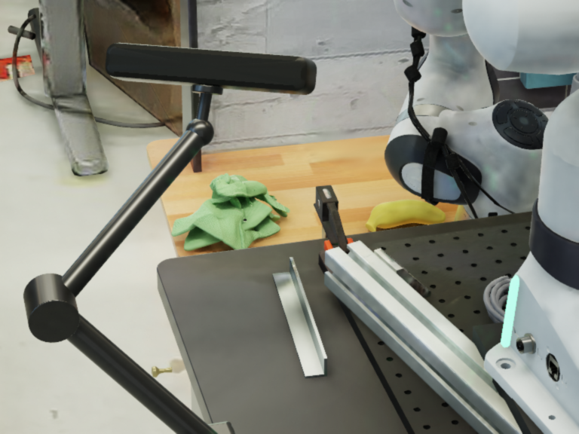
the green towel seen at (246, 215) camera range - 2.14 m
camera-to-yellow banana seen at (397, 217) distance - 2.15 m
the yellow banana seen at (397, 217) ↔ the angle bar seen at (308, 346) distance - 0.51 m
the angle bar seen at (308, 346) depth value - 1.66 m
distance from camera to pixel (48, 395) - 2.83 m
pixel (170, 56) depth value - 1.50 m
